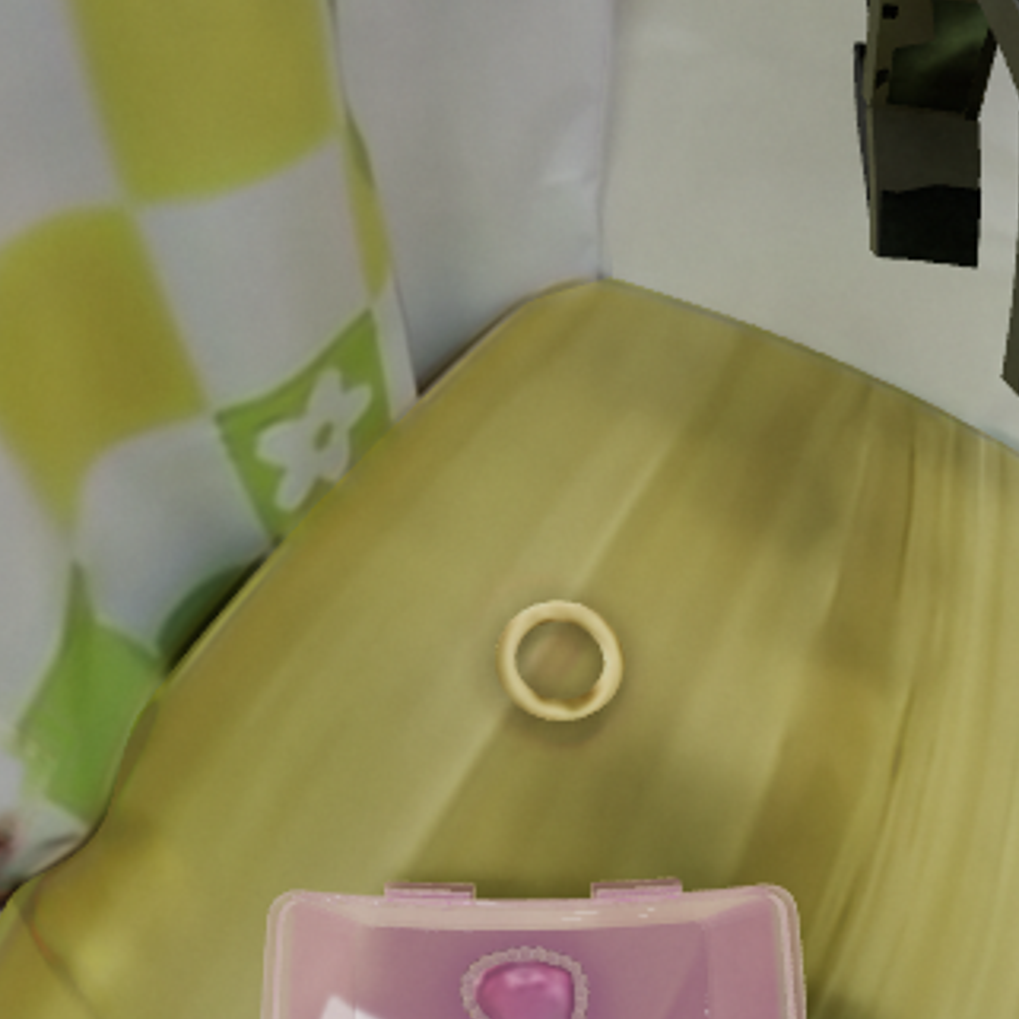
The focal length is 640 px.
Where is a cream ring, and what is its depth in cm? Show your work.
Pixel: (534, 699)
Edge pixels: (502, 631), (615, 688)
Size in pixels = √((615 - 502)² + (688 - 631)²) = 127 px
True size ≈ 3.8 cm
Depth = focal length × true size / size in pixels = 640 × 3.8 / 127 = 19.1 cm
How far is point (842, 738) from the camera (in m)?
0.18
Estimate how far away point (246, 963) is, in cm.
14.5
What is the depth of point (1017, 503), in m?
0.24
